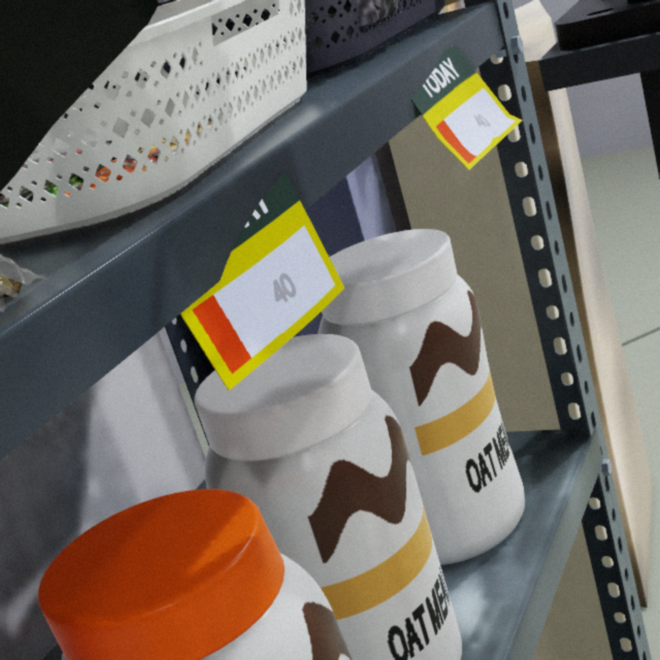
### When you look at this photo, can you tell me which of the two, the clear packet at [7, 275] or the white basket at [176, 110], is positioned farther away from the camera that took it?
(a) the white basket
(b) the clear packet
a

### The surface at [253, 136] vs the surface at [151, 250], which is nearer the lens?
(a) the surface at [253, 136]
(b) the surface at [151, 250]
b

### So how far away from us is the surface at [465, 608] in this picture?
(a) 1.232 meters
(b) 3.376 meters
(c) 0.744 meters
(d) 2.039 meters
c

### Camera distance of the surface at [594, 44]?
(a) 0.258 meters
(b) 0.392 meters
b

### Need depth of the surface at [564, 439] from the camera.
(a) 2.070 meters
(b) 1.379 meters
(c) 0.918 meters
c

